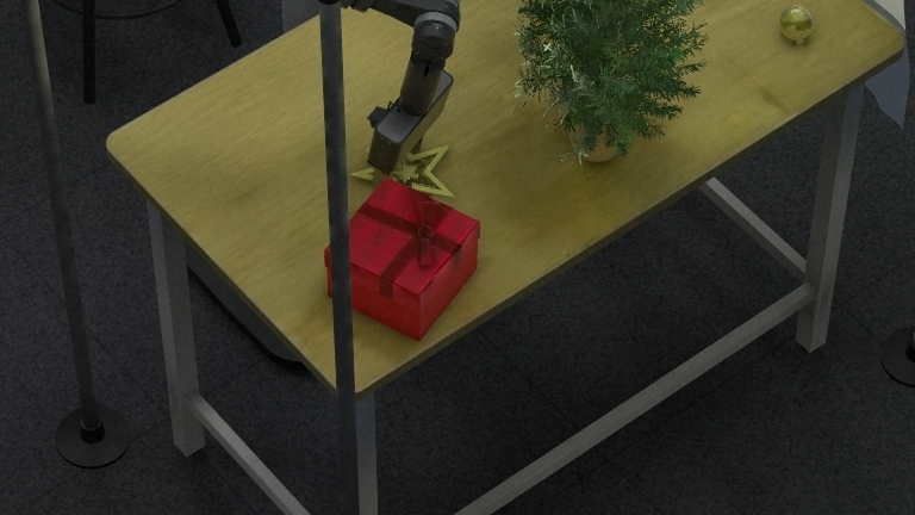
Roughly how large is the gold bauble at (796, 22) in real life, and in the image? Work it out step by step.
True span ≈ 5.1 cm
Opposite edges: (782, 11), (810, 33)
Span in the image = √((810 - 782)² + (33 - 11)²) = 36 px
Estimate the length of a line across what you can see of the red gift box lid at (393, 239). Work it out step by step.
True span ≈ 15.7 cm
Opposite edges: (351, 218), (454, 269)
Span in the image = √((454 - 351)² + (269 - 218)²) = 115 px
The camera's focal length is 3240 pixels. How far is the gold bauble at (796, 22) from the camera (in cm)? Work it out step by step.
Depth = focal length · true span / span in the image = 3240 · 5.1 / 36 = 459.0 cm
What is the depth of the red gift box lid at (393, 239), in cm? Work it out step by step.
Depth = focal length · true span / span in the image = 3240 · 15.7 / 115 = 442.3 cm
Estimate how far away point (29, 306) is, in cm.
533.8
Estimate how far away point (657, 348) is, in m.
5.288
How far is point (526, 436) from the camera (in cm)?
517.8
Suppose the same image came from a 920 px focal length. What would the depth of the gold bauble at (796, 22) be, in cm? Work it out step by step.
Depth = focal length · true span / span in the image = 920 · 5.1 / 36 = 130.3 cm
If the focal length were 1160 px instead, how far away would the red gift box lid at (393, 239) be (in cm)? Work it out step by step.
Depth = focal length · true span / span in the image = 1160 · 15.7 / 115 = 158.4 cm
